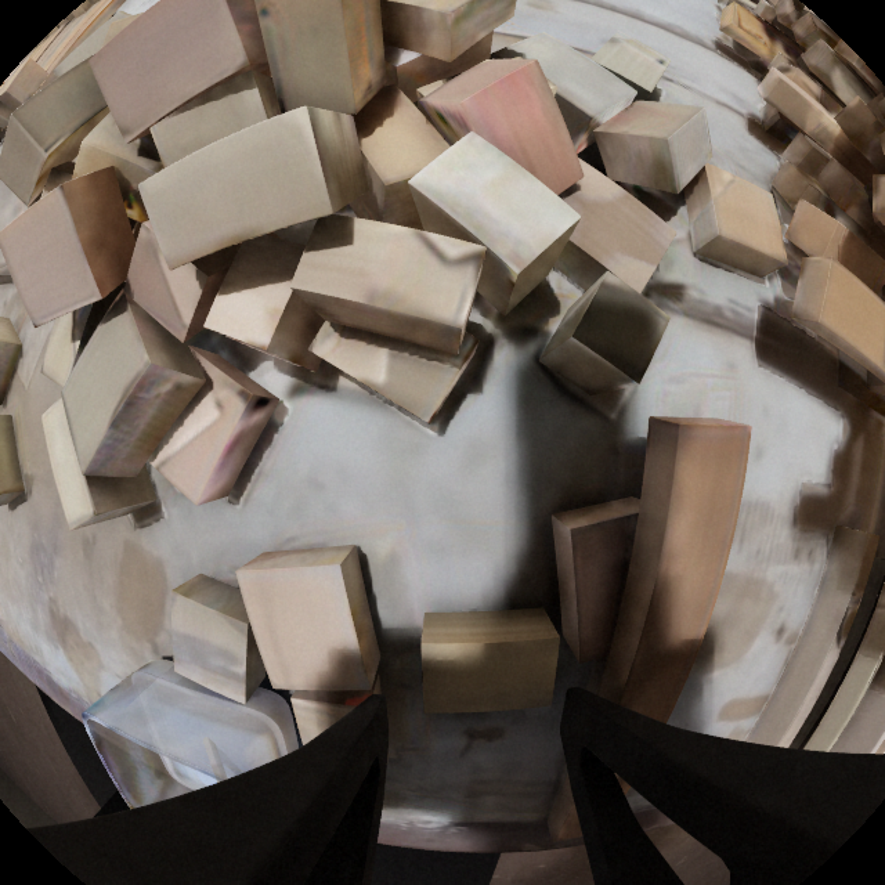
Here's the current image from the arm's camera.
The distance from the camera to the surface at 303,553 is 8cm.
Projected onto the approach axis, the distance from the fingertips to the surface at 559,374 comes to 2cm.
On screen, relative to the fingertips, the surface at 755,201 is higher.
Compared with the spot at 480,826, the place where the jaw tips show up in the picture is higher.
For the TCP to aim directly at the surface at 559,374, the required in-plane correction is 2cm right and 8cm up.
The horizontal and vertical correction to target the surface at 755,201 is 8cm right and 13cm up.
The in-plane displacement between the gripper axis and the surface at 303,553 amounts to 4cm left and 3cm up.
